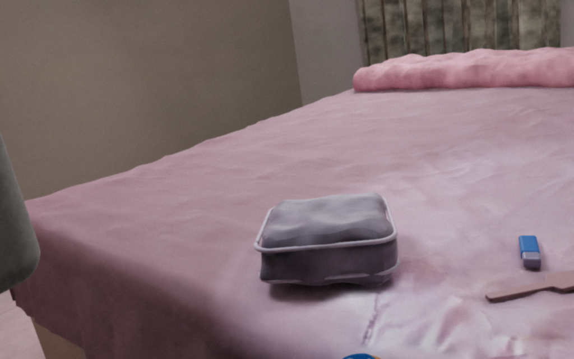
The light brown utensil at [551, 280] appears at a camera distance of 1.9 ft.
Weighing the rolled pink quilt at [554, 59] against the grey pouch at [360, 228] for camera distance, the nearer is the grey pouch.
When the surface at [420, 106] and the small blue grey block at [528, 255] are compared by camera distance, the farther is the surface at [420, 106].
How much farther the surface at [206, 152] is than the surface at [161, 185] from the camera: 0.9 ft.
The estimated distance from the grey pouch at [360, 228] to the small blue grey block at [528, 255] is 0.7 ft.
